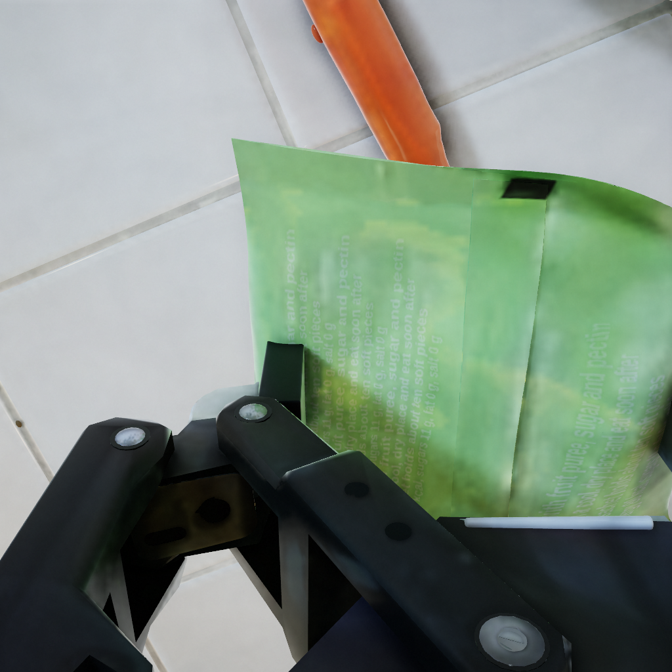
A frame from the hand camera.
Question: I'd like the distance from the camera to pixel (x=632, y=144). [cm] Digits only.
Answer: 22

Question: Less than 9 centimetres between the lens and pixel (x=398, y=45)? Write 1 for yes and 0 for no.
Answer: 0

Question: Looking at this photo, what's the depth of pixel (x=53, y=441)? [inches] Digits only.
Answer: 9

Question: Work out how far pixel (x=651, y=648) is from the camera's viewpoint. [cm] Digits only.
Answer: 8

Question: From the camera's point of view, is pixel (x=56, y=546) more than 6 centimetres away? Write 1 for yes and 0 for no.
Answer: 1

